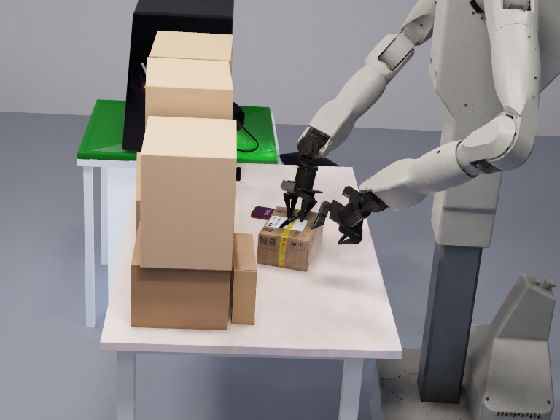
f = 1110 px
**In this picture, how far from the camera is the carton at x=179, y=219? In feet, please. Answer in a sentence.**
Relative to the camera, the carton at x=179, y=219 sits at a depth of 8.9 feet.

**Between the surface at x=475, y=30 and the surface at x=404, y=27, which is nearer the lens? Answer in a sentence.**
Of the surface at x=475, y=30 and the surface at x=404, y=27, the one nearer the lens is the surface at x=475, y=30.

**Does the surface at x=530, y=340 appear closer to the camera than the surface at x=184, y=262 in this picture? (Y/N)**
N.

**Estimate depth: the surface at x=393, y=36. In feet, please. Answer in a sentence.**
The surface at x=393, y=36 has a depth from the camera of 11.1 feet.

